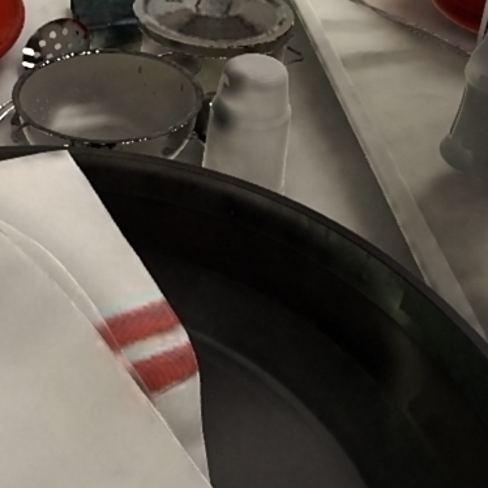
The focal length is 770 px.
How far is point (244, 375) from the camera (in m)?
0.29
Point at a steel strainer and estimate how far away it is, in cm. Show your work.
Position in the image: (72, 24)
Opposite edges: (23, 50), (87, 29)
Size in pixels = √((87 - 23)² + (50 - 29)²) = 67 px
Actual size ≈ 4.3 cm
Depth = focal length × actual size / size in pixels = 770 × 4.3 / 67 = 49.4 cm
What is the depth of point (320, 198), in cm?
39.3
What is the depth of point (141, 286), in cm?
22.8
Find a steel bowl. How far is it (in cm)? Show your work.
Position in the image: (59, 106)
Opposite edges: (11, 95), (200, 107)
Size in pixels = √((200 - 11)² + (107 - 95)²) = 189 px
Actual size ≈ 9.4 cm
Depth = focal length × actual size / size in pixels = 770 × 9.4 / 189 = 38.3 cm
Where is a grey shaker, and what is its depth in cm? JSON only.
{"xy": [478, 140], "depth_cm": 36.6}
